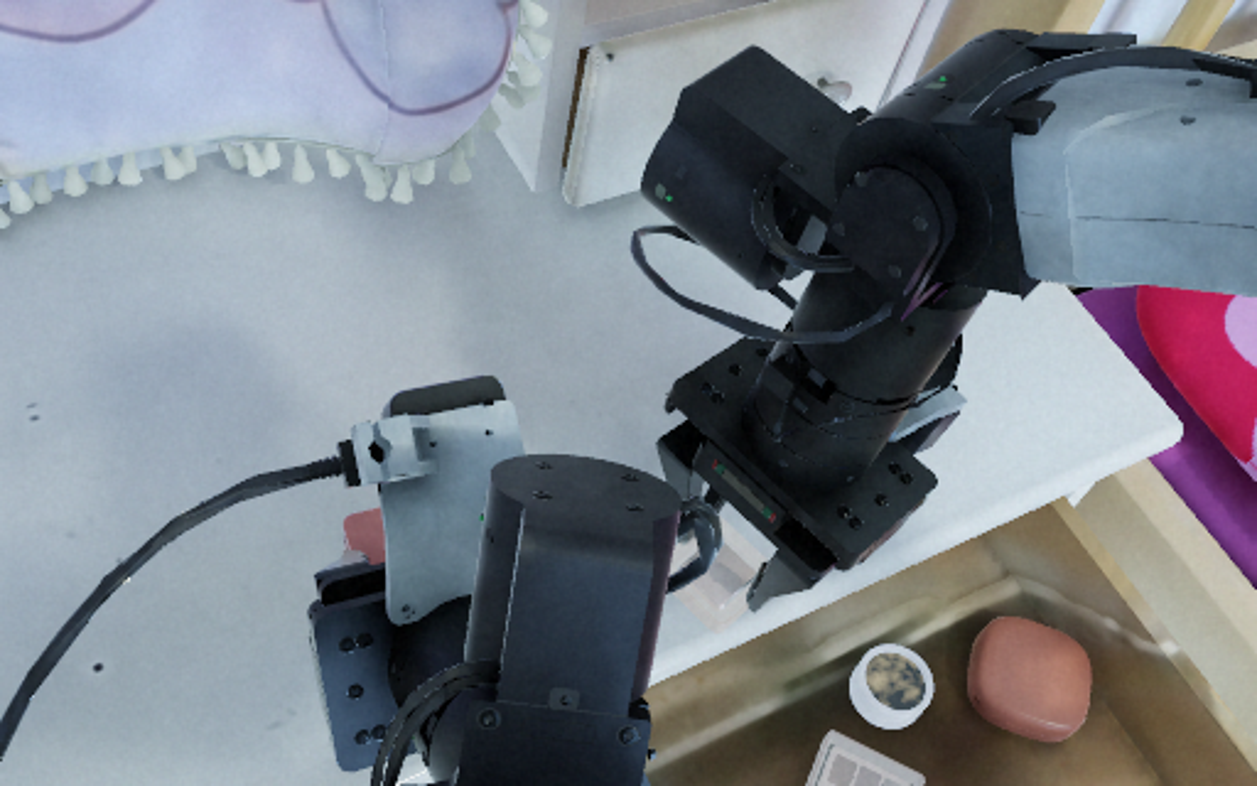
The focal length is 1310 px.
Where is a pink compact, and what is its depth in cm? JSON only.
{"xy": [1017, 696], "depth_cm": 76.1}
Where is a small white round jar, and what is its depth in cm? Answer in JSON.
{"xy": [860, 688], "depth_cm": 75.7}
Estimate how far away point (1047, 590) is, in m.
0.812
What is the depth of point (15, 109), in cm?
64.3
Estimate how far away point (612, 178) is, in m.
0.742
